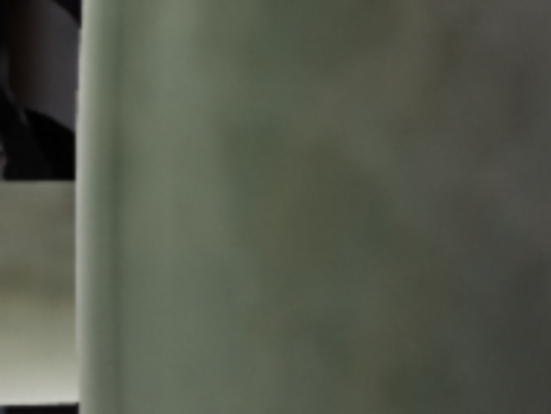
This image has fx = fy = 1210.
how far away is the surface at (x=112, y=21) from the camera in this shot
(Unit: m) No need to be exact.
The depth is 0.06 m.
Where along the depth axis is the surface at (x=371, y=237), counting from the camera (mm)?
Approximately 55 mm.
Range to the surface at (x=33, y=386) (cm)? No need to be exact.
About 11 cm.
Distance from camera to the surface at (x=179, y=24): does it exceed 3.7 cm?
Yes.
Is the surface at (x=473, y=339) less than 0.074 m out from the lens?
Yes.
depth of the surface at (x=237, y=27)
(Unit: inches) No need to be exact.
Close to 2 in.
